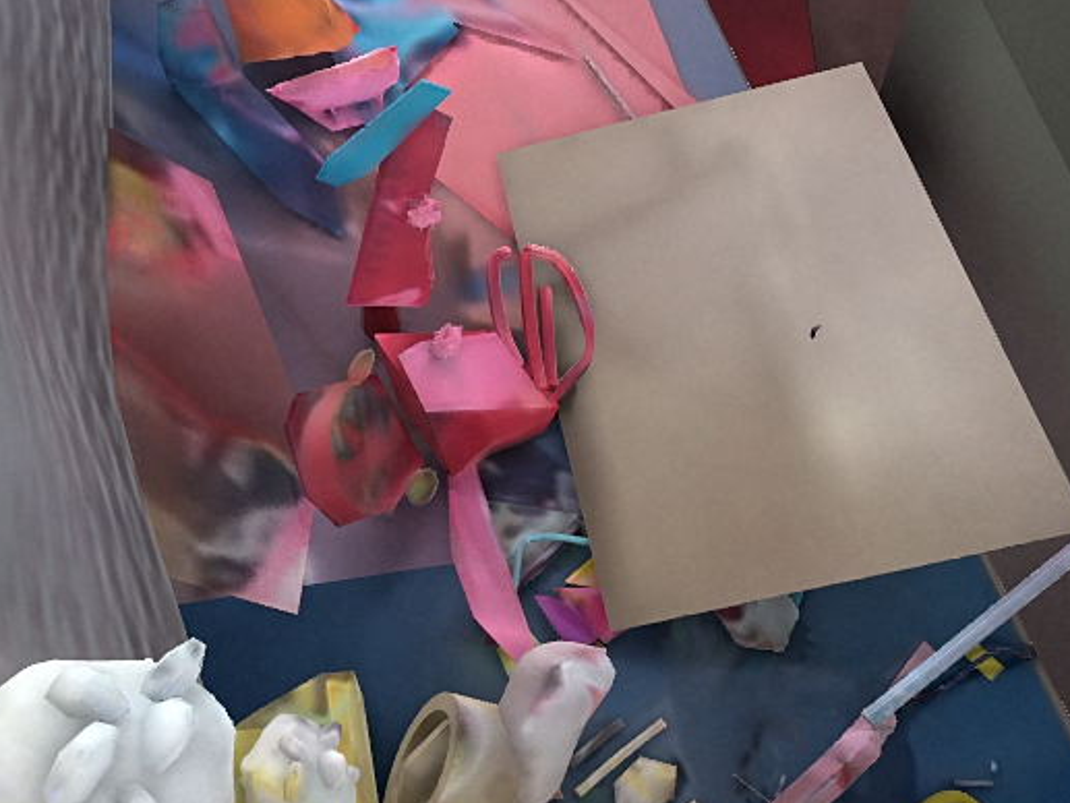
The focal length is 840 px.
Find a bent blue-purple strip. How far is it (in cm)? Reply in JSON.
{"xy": [205, 58], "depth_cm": 70.6}
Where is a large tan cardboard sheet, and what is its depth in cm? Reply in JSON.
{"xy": [833, 479], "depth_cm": 58.0}
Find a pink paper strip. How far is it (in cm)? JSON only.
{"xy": [483, 582], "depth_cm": 55.2}
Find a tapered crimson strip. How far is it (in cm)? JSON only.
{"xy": [394, 255], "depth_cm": 54.3}
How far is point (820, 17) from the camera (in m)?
1.480
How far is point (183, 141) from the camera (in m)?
0.718
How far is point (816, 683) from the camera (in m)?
0.593
